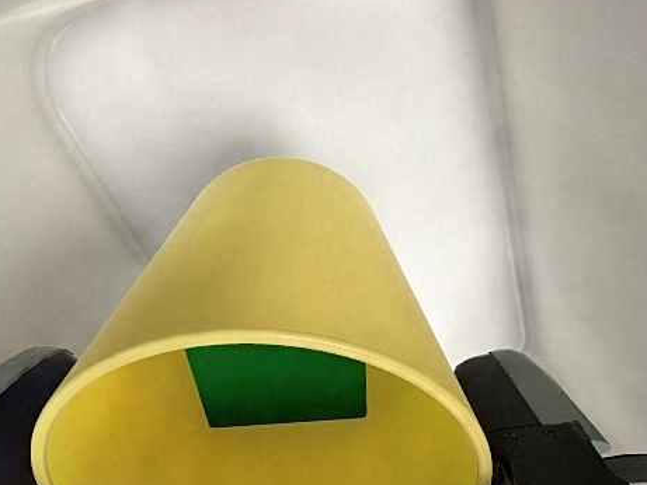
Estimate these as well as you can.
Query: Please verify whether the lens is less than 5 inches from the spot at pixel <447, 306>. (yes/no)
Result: no
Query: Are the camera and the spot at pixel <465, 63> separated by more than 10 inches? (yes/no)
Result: no
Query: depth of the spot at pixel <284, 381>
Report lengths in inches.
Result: The spot at pixel <284, 381> sits about 4.4 inches away.
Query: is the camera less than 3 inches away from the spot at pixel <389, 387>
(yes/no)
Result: no
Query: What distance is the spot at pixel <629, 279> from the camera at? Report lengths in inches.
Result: It's 6.6 inches away.
